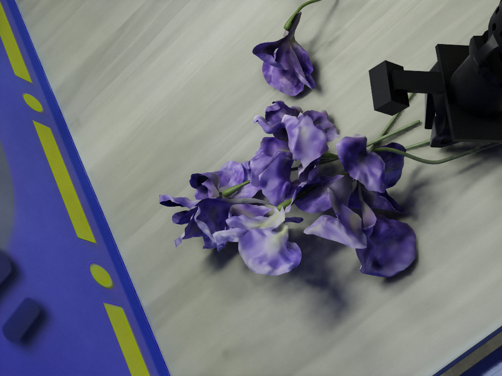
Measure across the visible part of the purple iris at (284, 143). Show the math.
Real size ~ 9.9 cm
Opposite edges: (256, 115), (320, 179)
Apparent size = sqrt((320 - 256)**2 + (179 - 115)**2) = 91 px
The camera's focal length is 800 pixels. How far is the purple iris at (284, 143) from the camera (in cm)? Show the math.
Distance from the camera = focal length * real size / apparent size = 800 * 9.9 / 91 = 87.0 cm
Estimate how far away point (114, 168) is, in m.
1.121
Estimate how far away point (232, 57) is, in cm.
105.7
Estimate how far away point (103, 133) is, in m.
1.154
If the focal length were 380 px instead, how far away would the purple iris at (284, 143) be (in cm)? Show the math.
Distance from the camera = focal length * real size / apparent size = 380 * 9.9 / 91 = 41.3 cm
